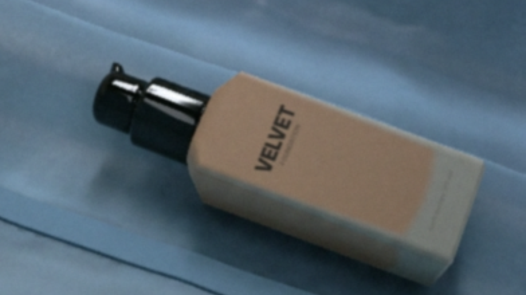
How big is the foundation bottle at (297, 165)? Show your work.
True span: about 8.4 cm
Endpoints: (137, 106), (464, 226)
Span in the image = sqrt((464 - 137)^2 + (226 - 106)^2) = 348 px
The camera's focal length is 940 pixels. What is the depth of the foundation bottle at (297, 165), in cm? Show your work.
Depth = focal length * true span / span in the image = 940 * 8.4 / 348 = 22.7 cm
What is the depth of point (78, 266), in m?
0.23
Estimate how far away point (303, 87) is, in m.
0.31
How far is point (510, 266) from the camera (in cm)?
24.6
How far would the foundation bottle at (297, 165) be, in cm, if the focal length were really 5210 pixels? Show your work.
Depth = focal length * true span / span in the image = 5210 * 8.4 / 348 = 125.8 cm
